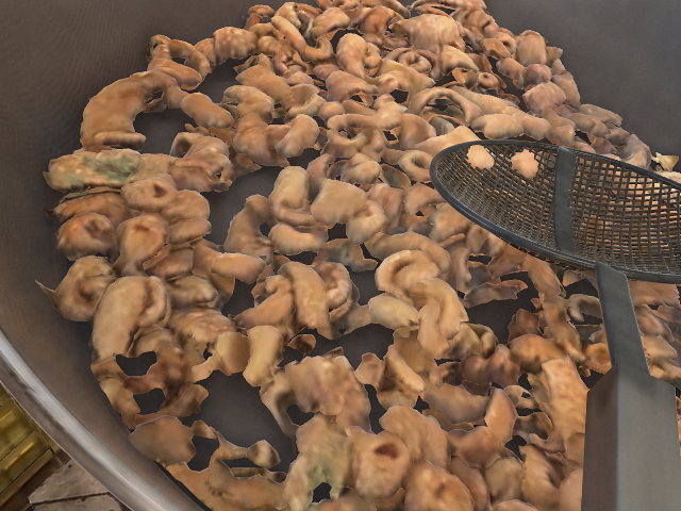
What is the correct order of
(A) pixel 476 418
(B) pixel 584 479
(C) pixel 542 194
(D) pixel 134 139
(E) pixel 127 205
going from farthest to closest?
(C) pixel 542 194 → (D) pixel 134 139 → (E) pixel 127 205 → (A) pixel 476 418 → (B) pixel 584 479

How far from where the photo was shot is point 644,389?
8.08 inches

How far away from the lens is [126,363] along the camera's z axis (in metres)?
0.340

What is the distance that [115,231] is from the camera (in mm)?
346

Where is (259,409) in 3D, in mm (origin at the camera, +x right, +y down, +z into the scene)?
(-45, 85, 340)

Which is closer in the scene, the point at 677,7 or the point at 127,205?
the point at 127,205

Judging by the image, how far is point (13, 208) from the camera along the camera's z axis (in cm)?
30.8

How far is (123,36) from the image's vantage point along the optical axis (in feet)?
1.465

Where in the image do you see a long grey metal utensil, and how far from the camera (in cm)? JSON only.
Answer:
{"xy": [643, 409], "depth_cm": 19.9}

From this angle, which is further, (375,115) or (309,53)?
(309,53)

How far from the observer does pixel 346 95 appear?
1.470ft

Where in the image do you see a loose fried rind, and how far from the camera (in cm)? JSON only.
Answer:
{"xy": [412, 422], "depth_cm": 29.8}

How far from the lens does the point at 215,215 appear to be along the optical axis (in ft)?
1.362

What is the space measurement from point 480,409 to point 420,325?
0.176 ft

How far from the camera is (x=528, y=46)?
22.20 inches

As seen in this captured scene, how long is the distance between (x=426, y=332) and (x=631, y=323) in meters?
0.105

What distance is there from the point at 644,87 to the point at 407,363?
40.1cm

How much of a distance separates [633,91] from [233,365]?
47.0 centimetres

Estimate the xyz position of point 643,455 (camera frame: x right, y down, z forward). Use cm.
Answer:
(9.2, 6.1, 18.6)
